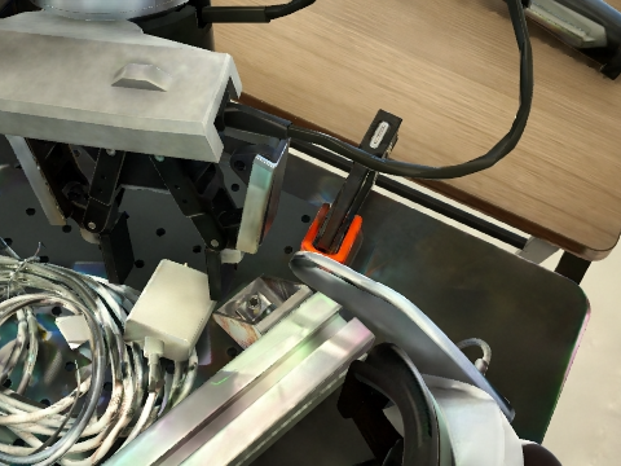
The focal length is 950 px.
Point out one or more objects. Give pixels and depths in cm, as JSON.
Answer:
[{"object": "white charger", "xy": [174, 295], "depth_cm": 51.9}, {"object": "headset", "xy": [436, 417], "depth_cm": 41.4}]

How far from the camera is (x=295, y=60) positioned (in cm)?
77.1

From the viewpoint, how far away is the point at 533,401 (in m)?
0.557

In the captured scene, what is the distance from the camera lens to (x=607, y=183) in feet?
2.415

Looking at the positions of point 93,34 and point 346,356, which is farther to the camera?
point 346,356

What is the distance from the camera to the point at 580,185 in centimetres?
73.2

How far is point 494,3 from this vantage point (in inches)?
32.59

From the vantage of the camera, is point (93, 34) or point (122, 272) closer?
point (93, 34)

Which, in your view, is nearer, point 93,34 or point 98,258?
point 93,34

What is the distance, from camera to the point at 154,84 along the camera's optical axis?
1.105ft

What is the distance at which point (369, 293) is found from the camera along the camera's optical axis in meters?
0.415

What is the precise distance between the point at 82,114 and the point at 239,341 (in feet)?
0.740

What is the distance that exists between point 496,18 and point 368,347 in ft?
1.350

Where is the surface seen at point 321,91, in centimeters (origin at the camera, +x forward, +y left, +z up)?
(75.7, -0.9, 11.3)

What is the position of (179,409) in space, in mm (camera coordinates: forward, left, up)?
(475, 66, -89)

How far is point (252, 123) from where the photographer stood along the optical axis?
0.342 meters

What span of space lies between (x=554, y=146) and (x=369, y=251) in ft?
0.757

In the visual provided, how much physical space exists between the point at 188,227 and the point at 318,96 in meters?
0.219
